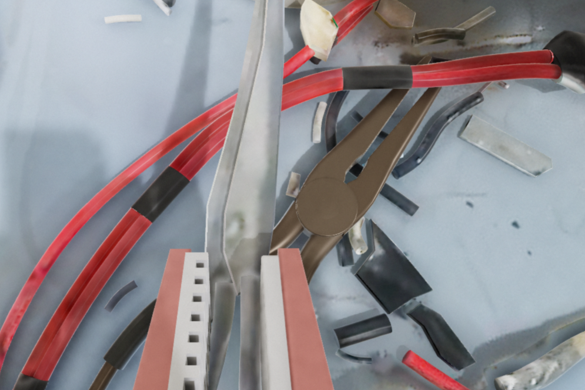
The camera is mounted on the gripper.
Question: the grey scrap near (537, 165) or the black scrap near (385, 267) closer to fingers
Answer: black scrap

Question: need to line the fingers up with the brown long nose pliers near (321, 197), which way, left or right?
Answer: right

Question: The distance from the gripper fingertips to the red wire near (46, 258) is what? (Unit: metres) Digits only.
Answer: 0.079

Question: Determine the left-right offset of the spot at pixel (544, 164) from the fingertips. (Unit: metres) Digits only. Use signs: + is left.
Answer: -0.097

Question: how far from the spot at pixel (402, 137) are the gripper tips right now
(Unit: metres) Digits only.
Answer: 0.084

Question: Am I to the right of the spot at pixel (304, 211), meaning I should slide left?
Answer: no

